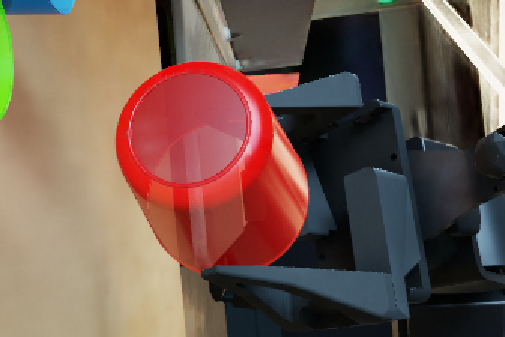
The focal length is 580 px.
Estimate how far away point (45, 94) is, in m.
0.54
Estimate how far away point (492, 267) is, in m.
0.32
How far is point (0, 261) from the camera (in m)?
0.42
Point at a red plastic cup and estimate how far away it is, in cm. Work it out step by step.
Pixel: (214, 172)
Endpoints: (140, 207), (283, 130)
Span in pixels = sqrt((283 - 140)^2 + (207 - 130)^2) = 162 px
Physical span: about 5.9 cm
Depth = focal length * physical span / span in pixels = 580 * 5.9 / 162 = 21.1 cm
